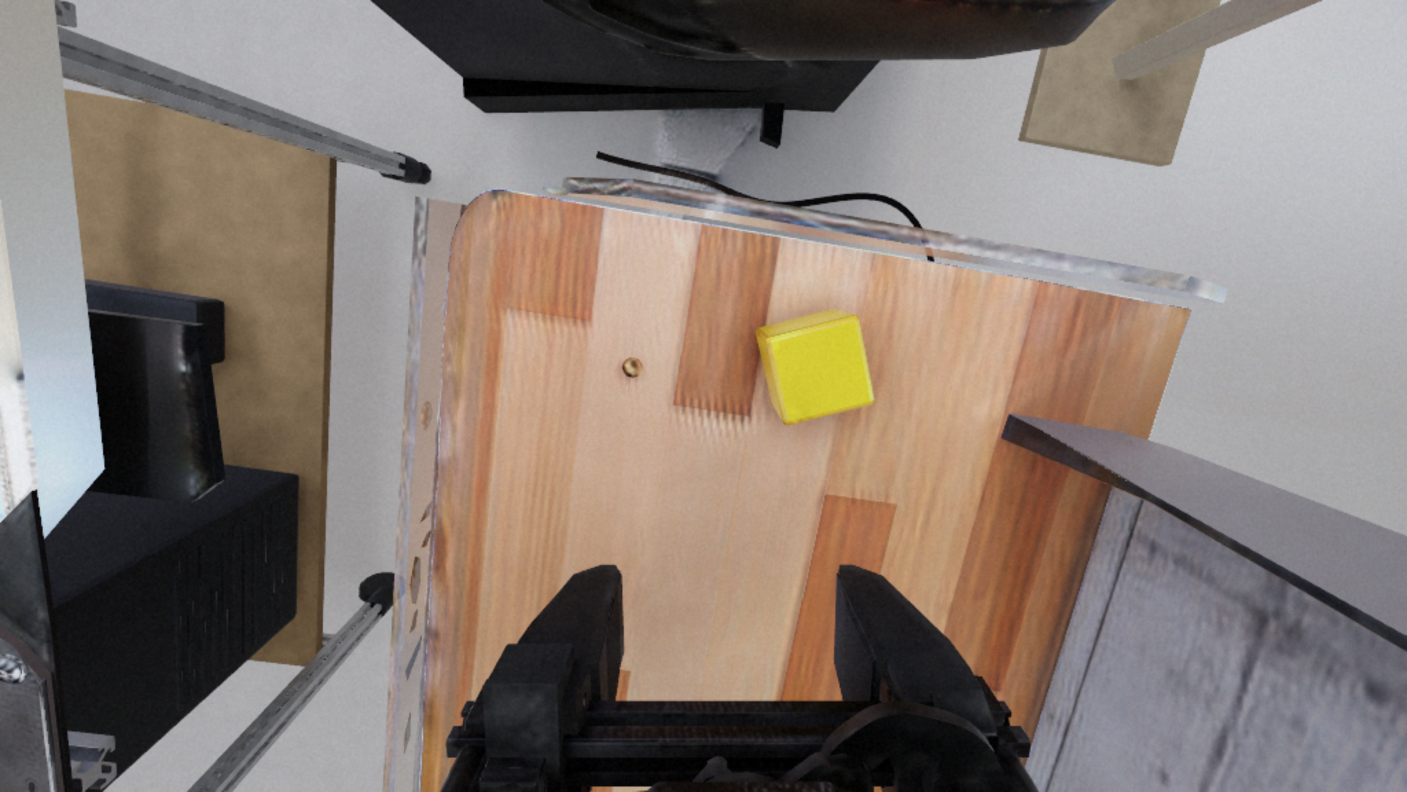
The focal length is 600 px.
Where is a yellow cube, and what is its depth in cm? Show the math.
Pixel: (827, 377)
Edges: (766, 378), (865, 353)
Apparent size = √((865 − 766)² + (378 − 353)²) = 102 px
Real size ≈ 3.2 cm
Depth = focal length × real size ÷ apparent size = 600 × 3.2 ÷ 102 = 18.8 cm
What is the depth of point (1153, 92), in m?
0.688
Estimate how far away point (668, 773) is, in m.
0.104
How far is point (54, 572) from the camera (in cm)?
39.3
